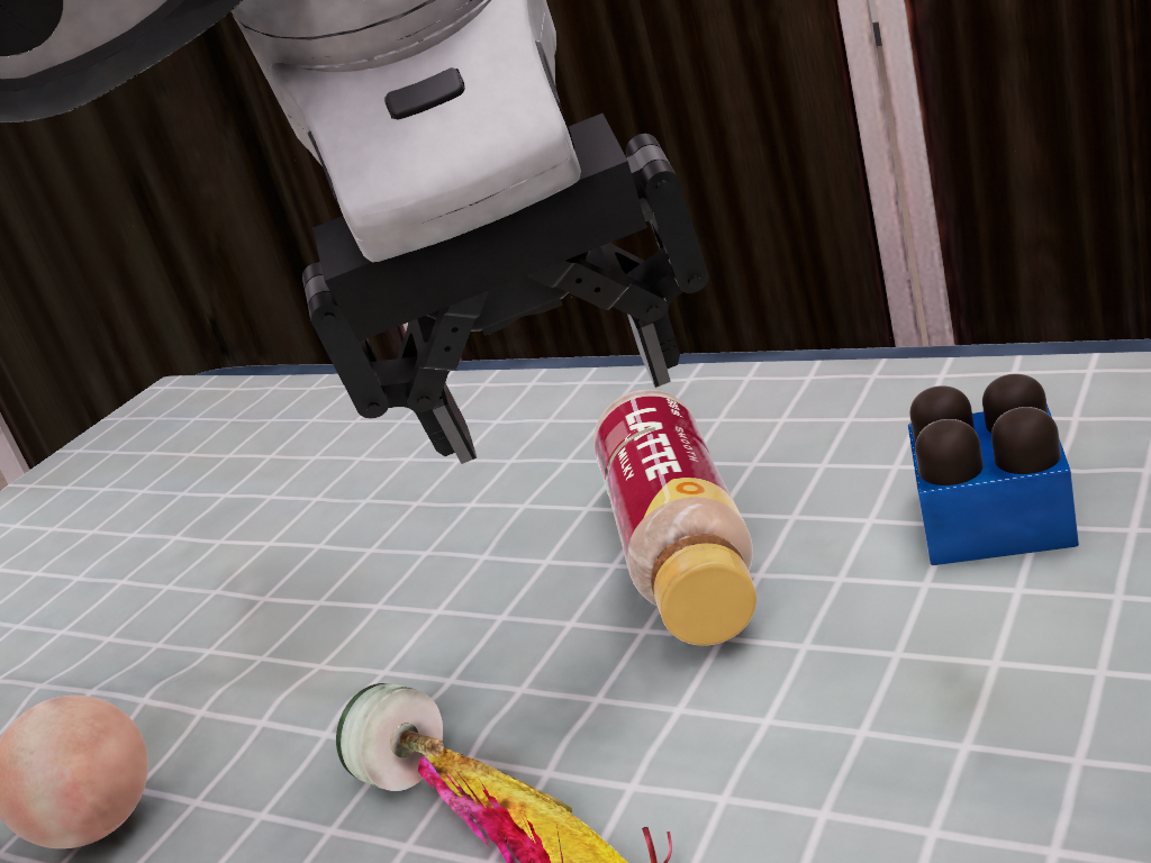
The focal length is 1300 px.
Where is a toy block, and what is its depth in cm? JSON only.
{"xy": [1005, 480], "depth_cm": 54.0}
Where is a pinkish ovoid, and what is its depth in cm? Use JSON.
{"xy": [66, 759], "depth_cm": 52.0}
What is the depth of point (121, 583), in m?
0.756
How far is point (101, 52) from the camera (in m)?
0.315
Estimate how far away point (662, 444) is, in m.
0.612
